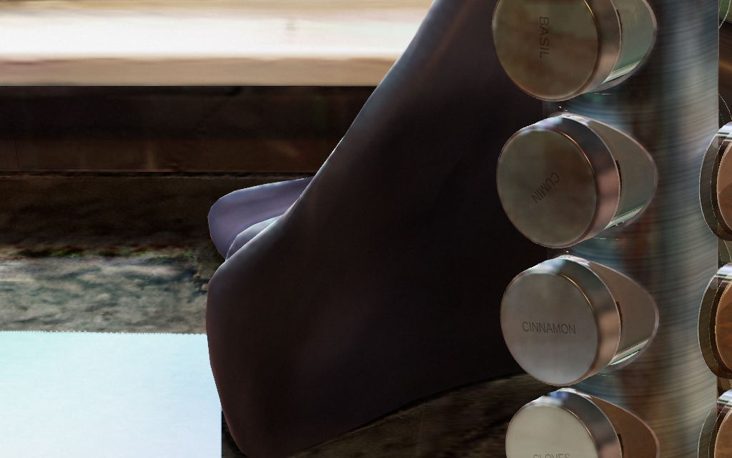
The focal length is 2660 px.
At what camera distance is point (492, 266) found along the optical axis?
114.3cm

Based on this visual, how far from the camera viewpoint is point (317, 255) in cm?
109.3

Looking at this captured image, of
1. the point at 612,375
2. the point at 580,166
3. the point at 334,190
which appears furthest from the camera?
the point at 334,190

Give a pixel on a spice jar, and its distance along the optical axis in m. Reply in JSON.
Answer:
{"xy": [558, 340], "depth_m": 0.949}

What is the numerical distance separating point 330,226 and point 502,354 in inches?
4.41

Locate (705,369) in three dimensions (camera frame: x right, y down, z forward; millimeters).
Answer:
(126, 52, 983)

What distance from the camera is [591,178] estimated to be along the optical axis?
2.985 ft

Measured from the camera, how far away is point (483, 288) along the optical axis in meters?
1.144

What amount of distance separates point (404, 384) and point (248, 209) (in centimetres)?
16.3

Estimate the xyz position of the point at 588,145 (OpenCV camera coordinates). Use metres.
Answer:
(0.076, -0.029, 0.913)

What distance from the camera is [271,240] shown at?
3.611 ft

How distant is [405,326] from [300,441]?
0.217 feet

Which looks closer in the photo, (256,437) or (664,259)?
(664,259)

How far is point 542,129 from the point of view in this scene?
0.918m

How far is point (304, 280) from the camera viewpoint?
43.07 inches

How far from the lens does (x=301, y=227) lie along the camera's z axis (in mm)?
1095

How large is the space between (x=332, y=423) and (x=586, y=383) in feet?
0.589
